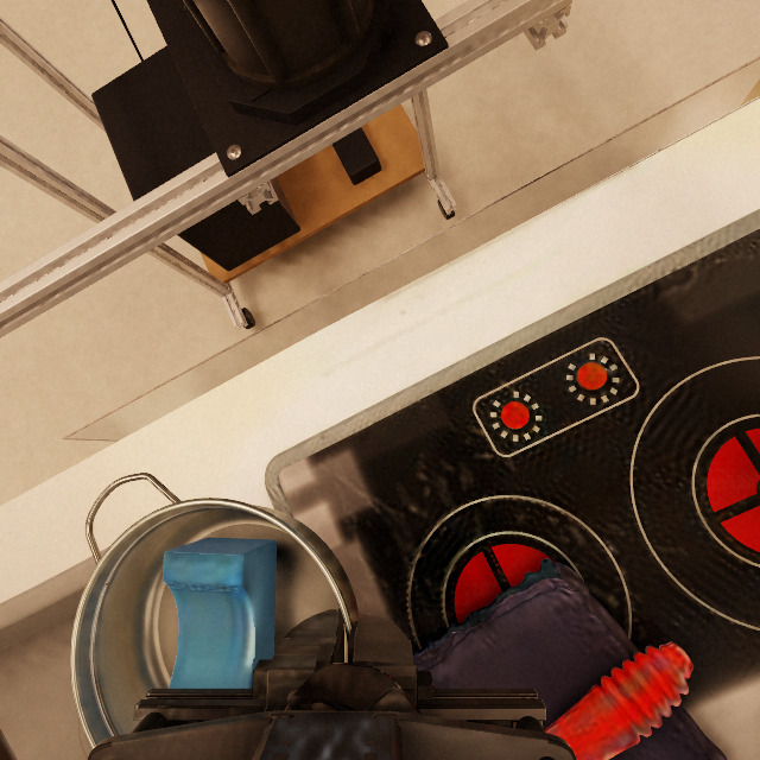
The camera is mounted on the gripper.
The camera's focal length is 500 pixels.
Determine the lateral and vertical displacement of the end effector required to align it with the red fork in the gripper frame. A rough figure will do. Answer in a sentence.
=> To aim the arm at the red fork, jog it 9 cm to the right and 2 cm down.
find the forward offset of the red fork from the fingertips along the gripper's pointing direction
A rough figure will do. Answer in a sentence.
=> The remaining forward travel before the fingers are even with the red fork is 1 cm.
